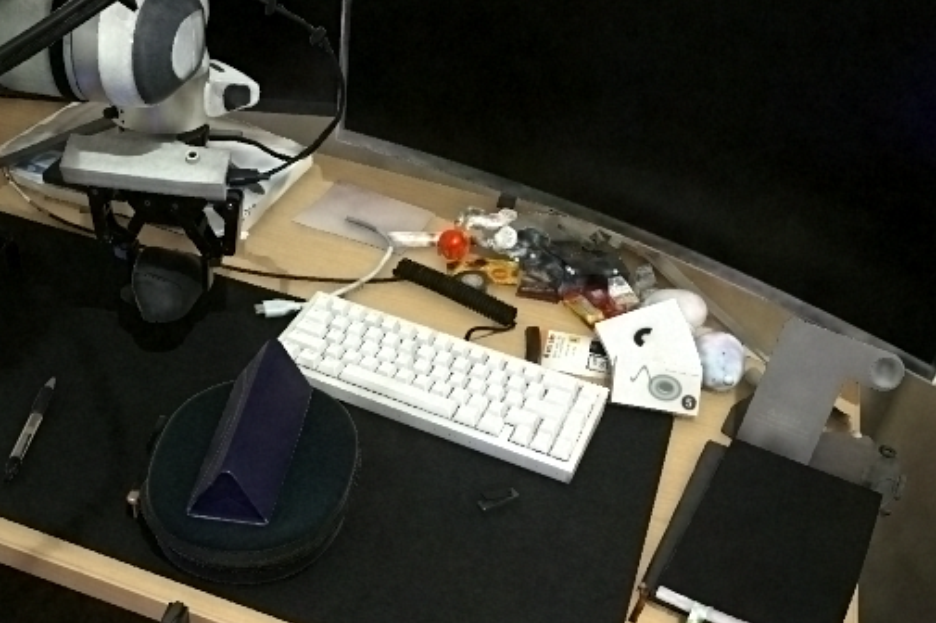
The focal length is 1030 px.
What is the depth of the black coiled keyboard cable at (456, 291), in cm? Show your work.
Physical size ≈ 14.9 cm
Edge pixels: (398, 264), (515, 318)
Size in pixels = √((515 - 398)² + (318 - 264)²) = 129 px
Distance = focal length · physical size / size in pixels = 1030 · 14.9 / 129 = 119.0 cm
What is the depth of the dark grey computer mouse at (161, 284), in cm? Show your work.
Physical size ≈ 7.0 cm
Edge pixels: (128, 284), (202, 284)
Size in pixels = 202 - 128 = 74 px
Distance = focal length · physical size / size in pixels = 1030 · 7.0 / 74 = 97.4 cm
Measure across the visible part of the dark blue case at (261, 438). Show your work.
Physical size ≈ 6.8 cm
Edge pixels: (218, 422), (294, 451)
Size in pixels = √((294 - 218)² + (451 - 422)²) = 81 px
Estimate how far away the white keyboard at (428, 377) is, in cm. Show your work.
Physical size ≈ 31.8 cm
Edge pixels: (287, 326), (591, 437)
Size in pixels = √((591 - 287)² + (437 - 326)²) = 324 px
Distance = focal length · physical size / size in pixels = 1030 · 31.8 / 324 = 101.1 cm
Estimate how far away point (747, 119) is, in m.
0.982
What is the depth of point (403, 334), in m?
1.034
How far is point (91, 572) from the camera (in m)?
0.812
